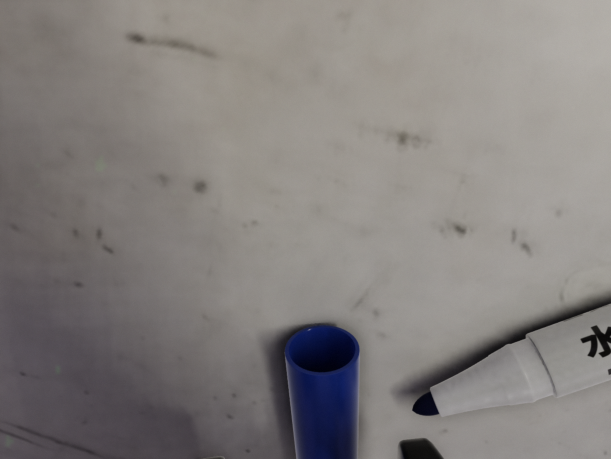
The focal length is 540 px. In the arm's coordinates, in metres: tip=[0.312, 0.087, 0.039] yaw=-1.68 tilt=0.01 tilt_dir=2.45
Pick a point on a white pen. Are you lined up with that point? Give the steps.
White pen: at (558, 345)
Where the gripper would land: (317, 442)
Error right in the picture ≈ 0.046 m
Error up in the picture ≈ 0.016 m
Picture right, in the arm's axes = (cos(yaw), sin(yaw)) = (cos(-1.68), sin(-1.68)) = (-0.109, -0.994)
Picture up, in the arm's axes = (-sin(yaw), cos(yaw)) = (0.994, -0.109)
Move = error right × picture right + error up × picture up = 0.046 × (-0.109, -0.994) + 0.016 × (0.994, -0.109) = (0.011, -0.047) m
Target = tip + move = (0.312, 0.087) + (0.011, -0.047) = (0.323, 0.040) m
Length of the move = √(0.011² + (-0.047)²) = 0.048 m
Lined up (within 0.02 m)? 0.048 ≥ 0.02, so no
